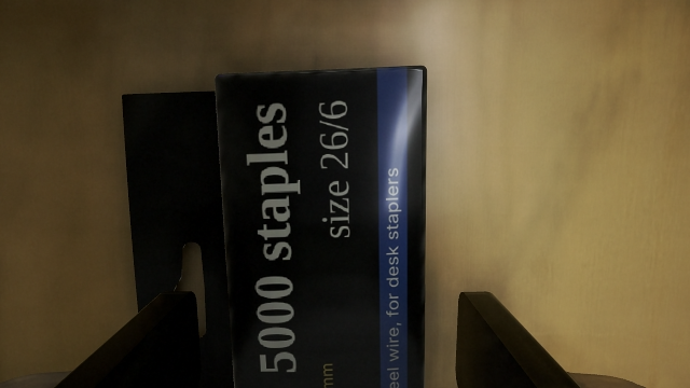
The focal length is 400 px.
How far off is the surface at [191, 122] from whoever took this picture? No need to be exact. Roughly 4in.
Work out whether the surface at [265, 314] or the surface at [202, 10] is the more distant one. The surface at [202, 10].
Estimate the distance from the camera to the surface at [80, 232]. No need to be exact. Roughly 4in.
